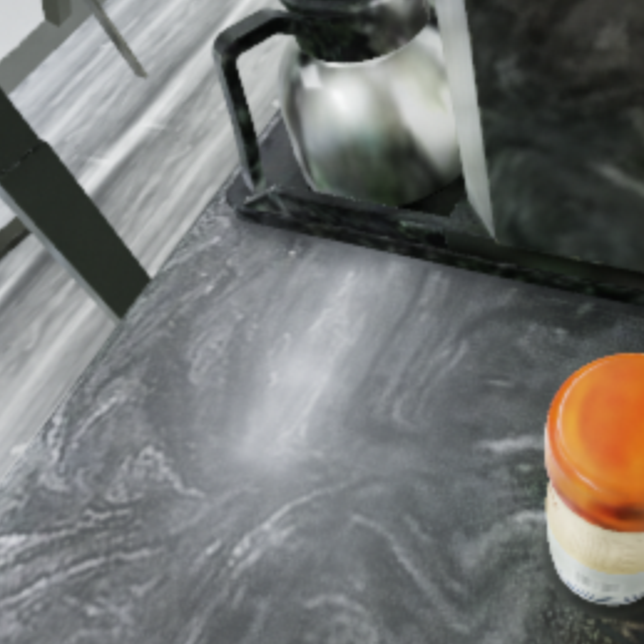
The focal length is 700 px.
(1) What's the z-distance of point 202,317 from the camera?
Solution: Its depth is about 61.4 cm.
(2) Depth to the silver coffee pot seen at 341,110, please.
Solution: Estimated at 53.9 cm.
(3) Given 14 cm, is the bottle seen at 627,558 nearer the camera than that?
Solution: No
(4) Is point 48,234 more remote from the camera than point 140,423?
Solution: Yes
